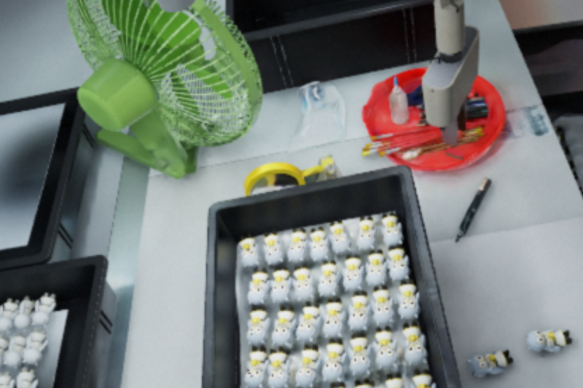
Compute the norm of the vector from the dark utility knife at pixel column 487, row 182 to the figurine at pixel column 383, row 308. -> 361 mm
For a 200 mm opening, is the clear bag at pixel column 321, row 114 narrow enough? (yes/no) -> yes
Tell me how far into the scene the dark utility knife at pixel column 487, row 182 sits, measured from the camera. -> 1122 mm
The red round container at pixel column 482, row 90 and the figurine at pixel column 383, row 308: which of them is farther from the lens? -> the red round container
